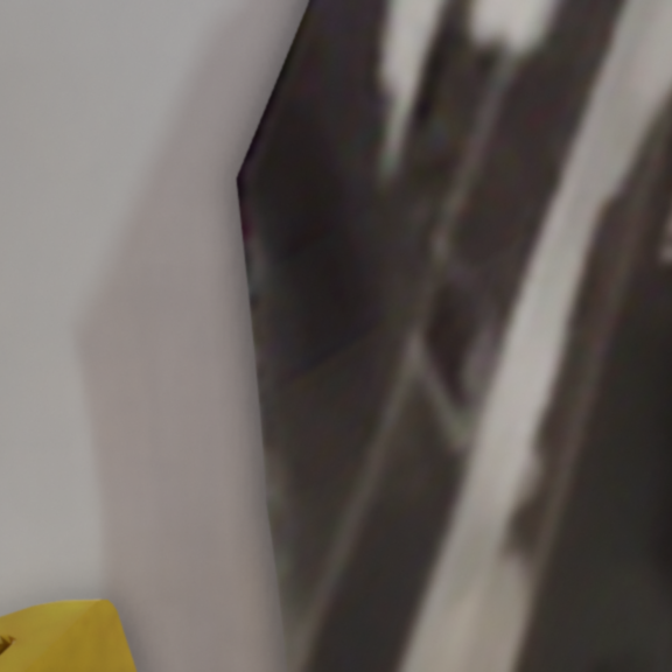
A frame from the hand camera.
Q: how far are the fingertips from point [609, 413]? about 2.3 cm
Measure the sideways offset of point [657, 72] from the jaws. 1.2 cm right
How far in front of the tool tip does point [657, 72] sit along the gripper's pointing direction, ignoring sideways offset? about 4.0 cm
